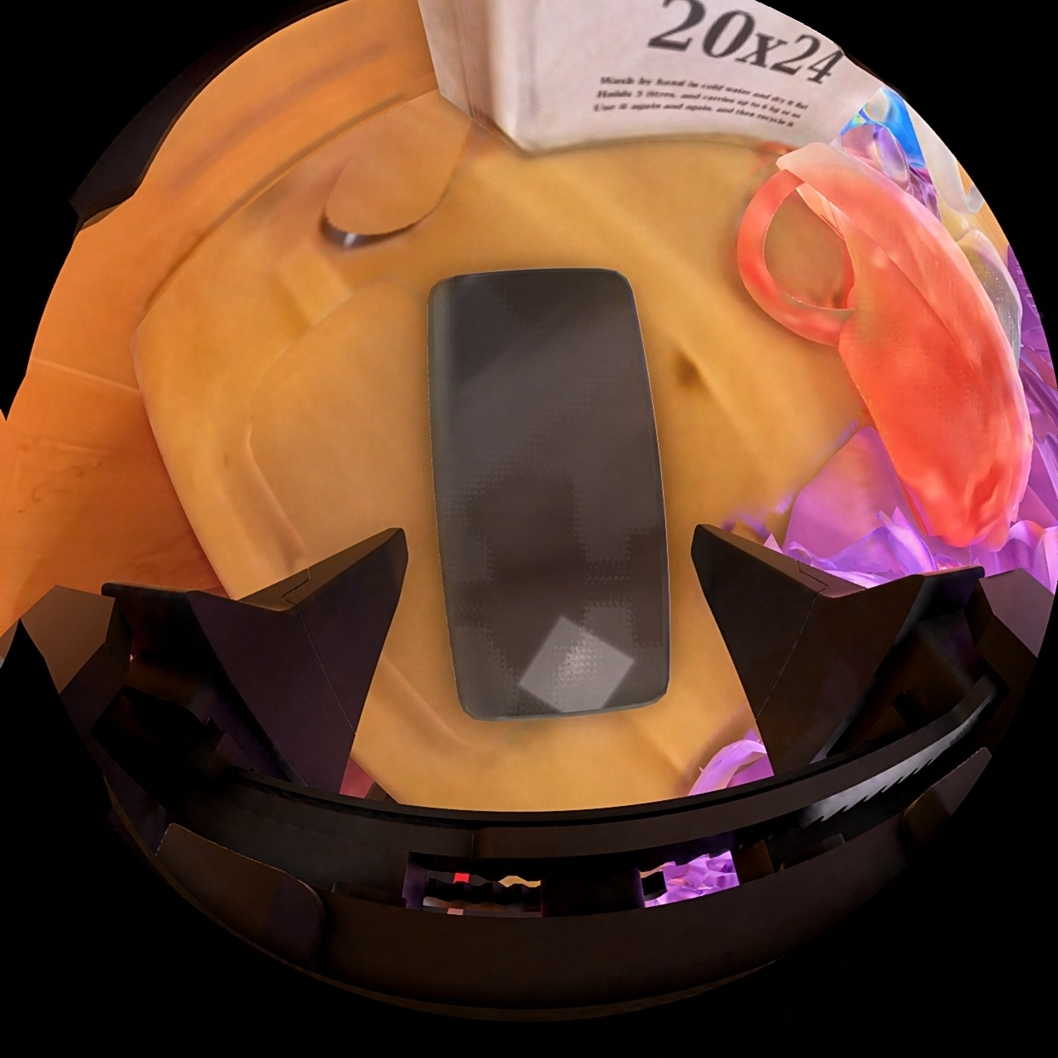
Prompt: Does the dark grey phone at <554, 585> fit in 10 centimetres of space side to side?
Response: Yes

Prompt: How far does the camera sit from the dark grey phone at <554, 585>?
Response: 12.5 centimetres

